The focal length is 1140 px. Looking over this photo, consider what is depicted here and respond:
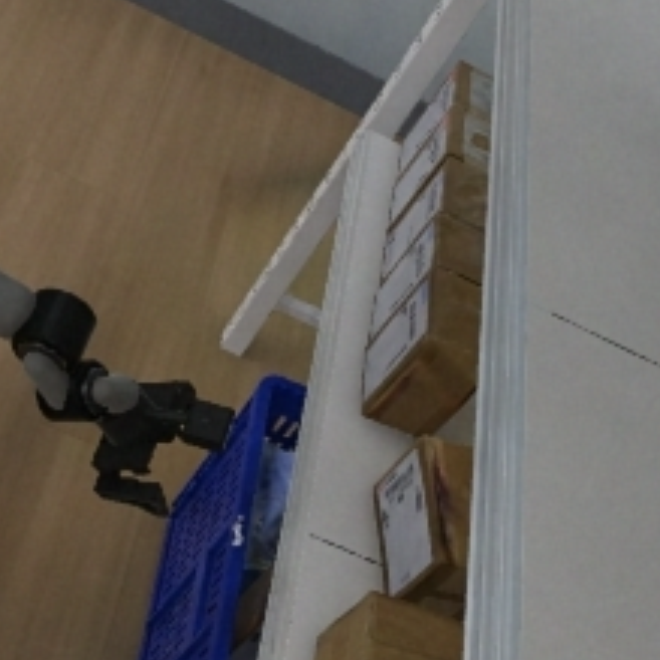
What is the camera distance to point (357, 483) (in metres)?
1.190

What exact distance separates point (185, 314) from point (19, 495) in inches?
19.65

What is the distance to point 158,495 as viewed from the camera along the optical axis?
1.100 m

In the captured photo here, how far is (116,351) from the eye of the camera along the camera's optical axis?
1.817 meters

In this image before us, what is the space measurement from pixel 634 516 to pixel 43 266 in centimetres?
128.3

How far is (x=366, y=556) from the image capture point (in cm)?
113.4

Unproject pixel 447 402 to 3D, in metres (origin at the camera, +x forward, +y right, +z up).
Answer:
(1.230, 0.121, -0.078)

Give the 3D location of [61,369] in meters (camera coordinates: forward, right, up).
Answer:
(0.995, -0.238, -0.034)

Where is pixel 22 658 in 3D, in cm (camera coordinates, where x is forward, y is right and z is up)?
(140.9, -39.5, -42.4)

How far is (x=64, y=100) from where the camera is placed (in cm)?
214.4

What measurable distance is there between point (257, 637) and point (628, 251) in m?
0.586

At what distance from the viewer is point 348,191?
61.65 inches

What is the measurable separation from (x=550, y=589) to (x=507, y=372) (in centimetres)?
18.4

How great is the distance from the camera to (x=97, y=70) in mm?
2247

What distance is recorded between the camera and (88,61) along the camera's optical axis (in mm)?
2251

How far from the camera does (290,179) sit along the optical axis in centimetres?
232.1
